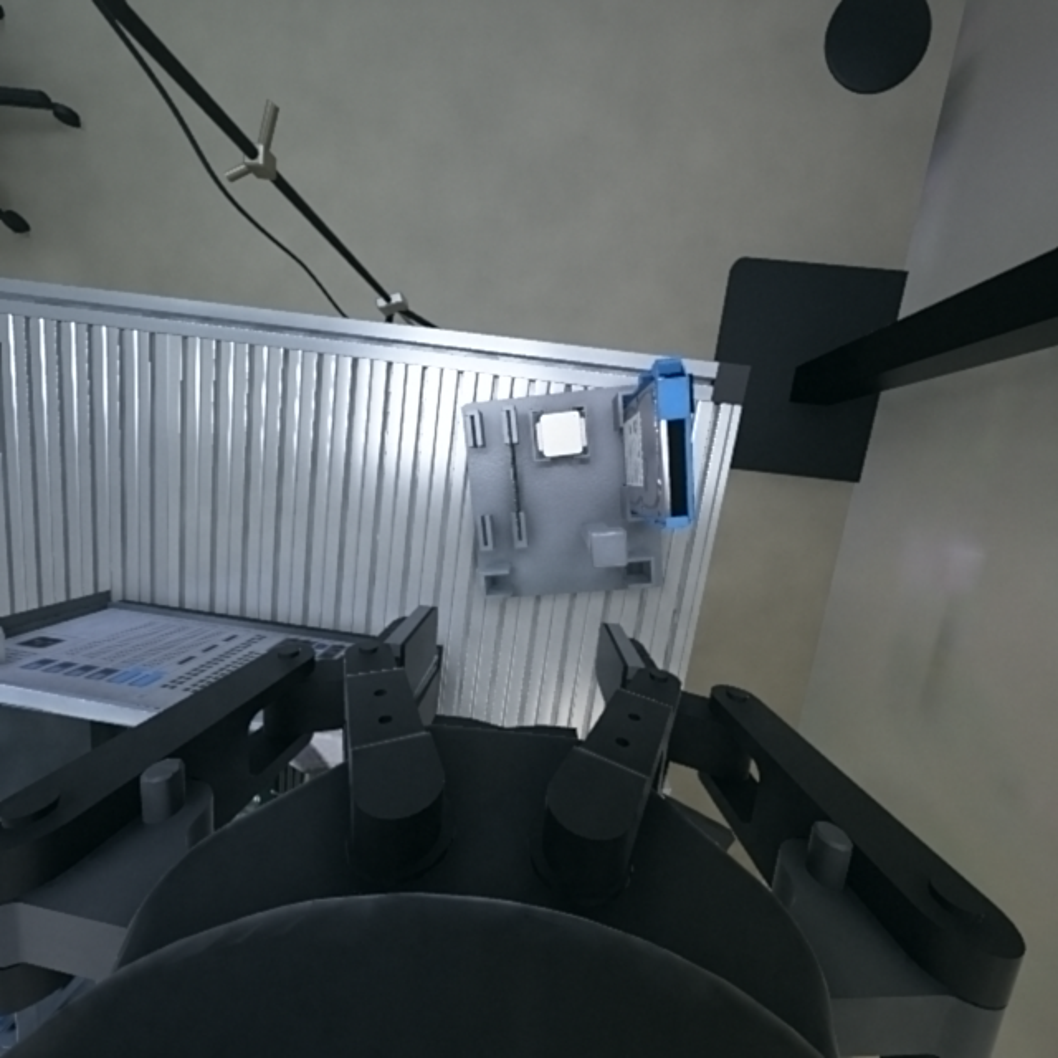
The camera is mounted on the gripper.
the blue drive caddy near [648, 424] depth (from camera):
291 mm.
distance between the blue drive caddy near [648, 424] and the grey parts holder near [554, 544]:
185 mm.
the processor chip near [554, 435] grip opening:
51 mm.
